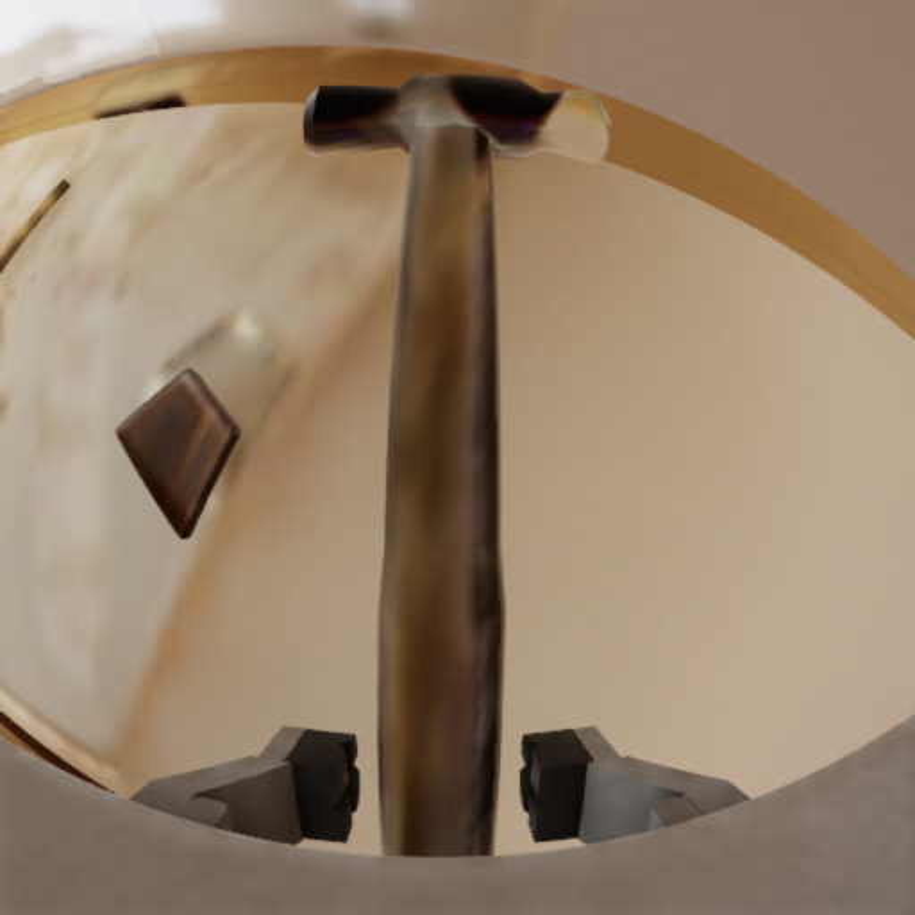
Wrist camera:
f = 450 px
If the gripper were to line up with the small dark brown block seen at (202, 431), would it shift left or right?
left

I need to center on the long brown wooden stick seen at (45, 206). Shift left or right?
left

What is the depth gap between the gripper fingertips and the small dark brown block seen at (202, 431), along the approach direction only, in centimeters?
about 4.1 centimeters

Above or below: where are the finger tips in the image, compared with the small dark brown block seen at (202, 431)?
below

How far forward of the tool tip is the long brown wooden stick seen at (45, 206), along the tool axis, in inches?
about 1.5 inches

